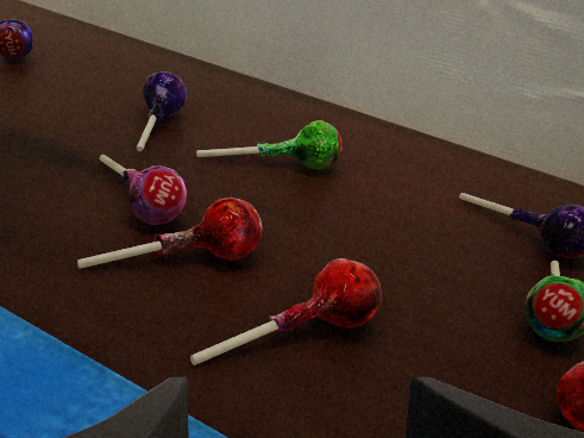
Looking down the gripper's axis, the fingertips are behind the purple lollipop at (576, 238) by 23.4 cm.
Relative to the fingertips, the closer of the green lollipop at (551, 299) and the red lollipop at (343, 286) is the red lollipop.
The pink lollipop at (146, 193) is located 21.9 cm from the end effector's fingertips.
The surface at (69, 408) sits 10.3 cm from the gripper's fingertips.
